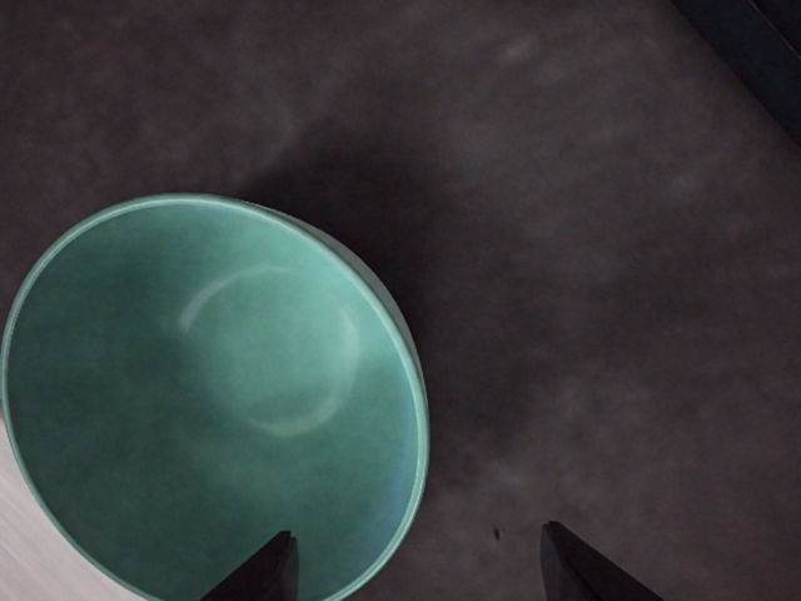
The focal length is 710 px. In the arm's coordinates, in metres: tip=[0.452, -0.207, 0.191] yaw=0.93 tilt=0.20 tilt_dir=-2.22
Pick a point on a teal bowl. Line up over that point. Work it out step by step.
Teal bowl: pixel (192, 447)
Spot straight below the gripper: (474, 360)
Gap right in the picture ≈ -0.094 m
Gap up in the picture ≈ -0.031 m
Picture right, in the arm's axes = (cos(yaw), sin(yaw)) = (cos(0.93), sin(0.93)) = (0.598, 0.802)
Picture up, in the arm's axes = (-sin(yaw), cos(yaw)) = (-0.802, 0.598)
Move = gap right × picture right + gap up × picture up = -0.094 × (0.598, 0.802) + (-0.031) × (-0.802, 0.598) = (-0.031, -0.094) m
Target = tip + move = (0.452, -0.207) + (-0.031, -0.094) = (0.421, -0.301) m
Length of the move = √((-0.031)² + (-0.094)²) = 0.099 m
Lined up before moving (within 0.02 m)? 0.099 ≥ 0.02, so no
